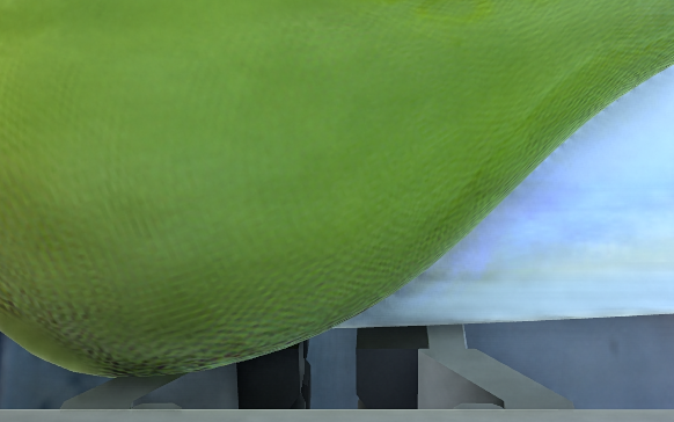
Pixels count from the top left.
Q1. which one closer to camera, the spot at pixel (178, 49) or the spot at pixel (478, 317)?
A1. spot at pixel (178, 49)

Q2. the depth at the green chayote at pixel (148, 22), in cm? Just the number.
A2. 11.6

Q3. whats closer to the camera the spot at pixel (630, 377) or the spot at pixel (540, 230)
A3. spot at pixel (540, 230)

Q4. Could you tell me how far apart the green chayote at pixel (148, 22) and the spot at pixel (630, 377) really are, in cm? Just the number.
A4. 10.7

